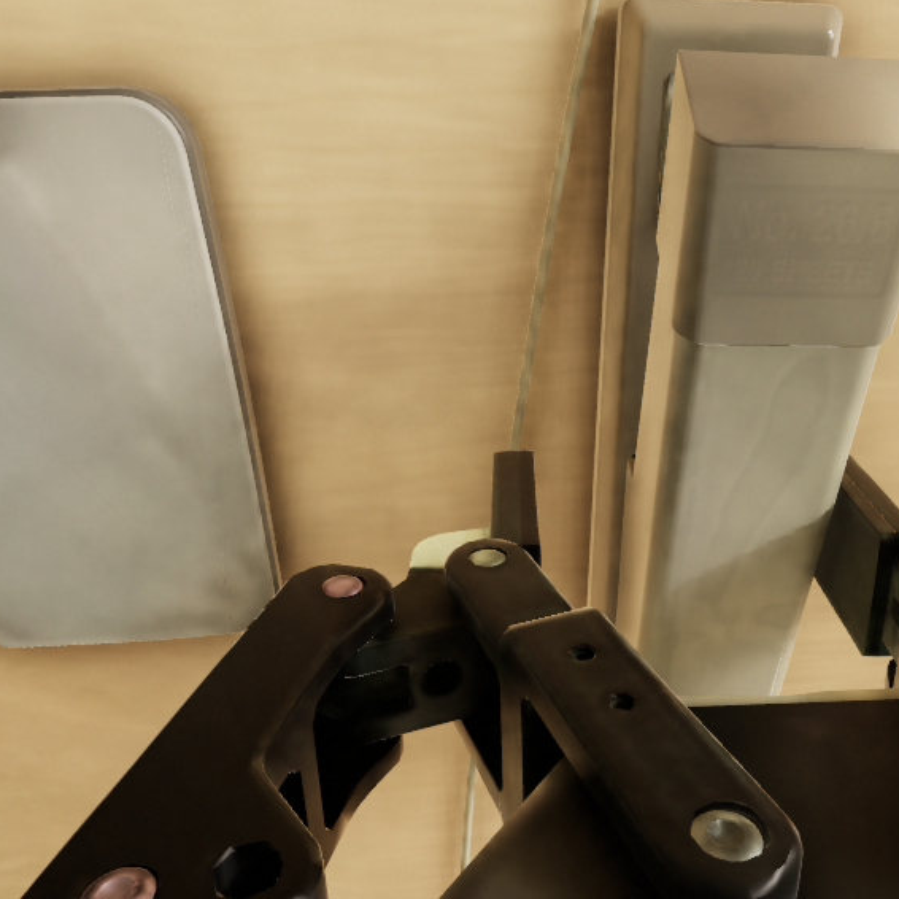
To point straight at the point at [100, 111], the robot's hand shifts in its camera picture up.
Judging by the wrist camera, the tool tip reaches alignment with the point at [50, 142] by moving up.
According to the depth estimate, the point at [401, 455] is 193 mm from the camera.
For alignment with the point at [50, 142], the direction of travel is left.
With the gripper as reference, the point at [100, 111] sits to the left.
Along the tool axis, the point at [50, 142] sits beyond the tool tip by 11 mm.
